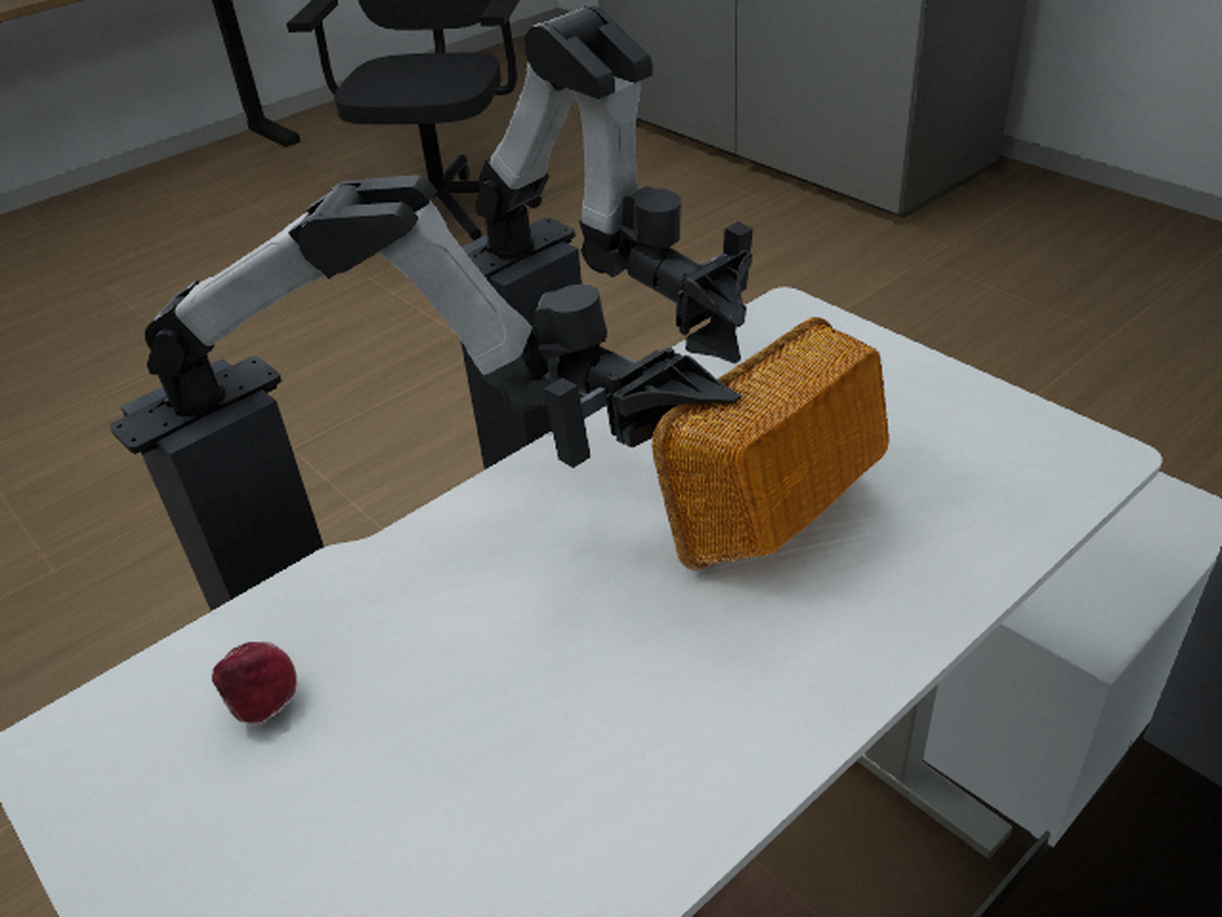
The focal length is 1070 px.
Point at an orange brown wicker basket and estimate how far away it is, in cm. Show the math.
Position in the image: (804, 394)
Opposite edges: (668, 516), (881, 374)
Apparent span = sqrt((881 - 668)^2 + (516 - 374)^2) = 256 px
Real span ≈ 27.9 cm
Distance = focal length * real span / apparent span = 1070 * 27.9 / 256 = 116.6 cm
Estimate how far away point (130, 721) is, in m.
1.07
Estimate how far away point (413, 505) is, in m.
2.49
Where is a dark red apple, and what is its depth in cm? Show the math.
Position in the image: (266, 675)
Opposite edges: (235, 647), (278, 712)
Apparent span = sqrt((278 - 235)^2 + (712 - 647)^2) = 78 px
Real span ≈ 7.7 cm
Distance = focal length * real span / apparent span = 1070 * 7.7 / 78 = 105.6 cm
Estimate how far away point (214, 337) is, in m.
1.21
